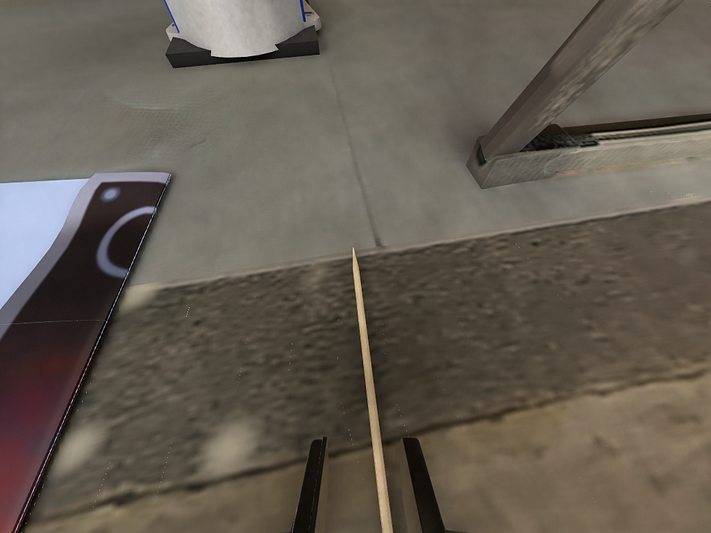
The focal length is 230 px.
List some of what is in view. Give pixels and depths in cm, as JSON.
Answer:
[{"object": "thin wooden skewer", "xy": [367, 370], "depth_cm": 11.1}]

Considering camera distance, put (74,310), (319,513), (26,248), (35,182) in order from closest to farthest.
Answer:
(319,513) → (74,310) → (26,248) → (35,182)

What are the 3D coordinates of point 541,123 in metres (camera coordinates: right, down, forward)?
(0.103, -0.079, 0.126)

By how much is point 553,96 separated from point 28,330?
287mm

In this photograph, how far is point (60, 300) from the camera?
126mm

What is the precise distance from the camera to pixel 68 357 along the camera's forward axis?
0.372 ft

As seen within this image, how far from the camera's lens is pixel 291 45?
26.4 cm

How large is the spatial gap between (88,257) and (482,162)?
0.872 ft

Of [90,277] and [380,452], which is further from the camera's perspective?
[90,277]

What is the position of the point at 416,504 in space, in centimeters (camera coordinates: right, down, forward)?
(1.7, 6.7, 6.4)

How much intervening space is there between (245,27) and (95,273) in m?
0.28

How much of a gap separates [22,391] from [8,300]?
0.06m

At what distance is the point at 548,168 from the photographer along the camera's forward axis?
0.533 ft

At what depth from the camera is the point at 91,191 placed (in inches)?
6.38

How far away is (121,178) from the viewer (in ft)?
0.56

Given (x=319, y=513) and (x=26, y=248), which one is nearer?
(x=319, y=513)

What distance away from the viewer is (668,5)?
0.08 m

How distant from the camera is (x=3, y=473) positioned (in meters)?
0.09
